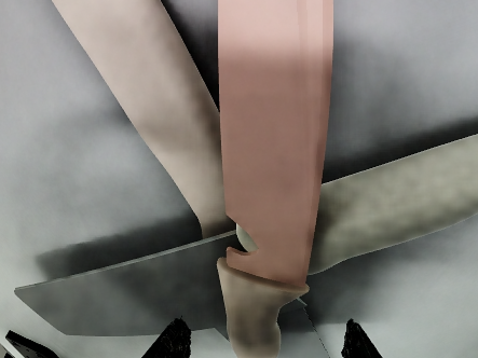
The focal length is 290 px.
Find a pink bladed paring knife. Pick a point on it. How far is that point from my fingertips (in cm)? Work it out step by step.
Where the fingertips would meet: at (264, 331), depth ≈ 10.8 cm
Pink bladed paring knife: at (260, 175), depth ≈ 5.8 cm
Ahead = object depth − fingertip depth = 5.8 − 10.8 = -5.0 cm
Right of the fingertips ≈ 0.2 cm
Down from the fingertips ≈ -6.0 cm
Straight-line distance = √(ahead² + right² + down²) = √((-5.0)² + 0.2² + (-6.0)²) = 7.8 cm
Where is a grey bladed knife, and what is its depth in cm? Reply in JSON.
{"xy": [142, 45], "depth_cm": 5.9}
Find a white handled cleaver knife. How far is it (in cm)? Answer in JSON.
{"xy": [432, 197], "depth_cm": 6.9}
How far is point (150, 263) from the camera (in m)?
0.087
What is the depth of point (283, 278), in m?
0.083
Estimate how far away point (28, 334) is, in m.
0.187
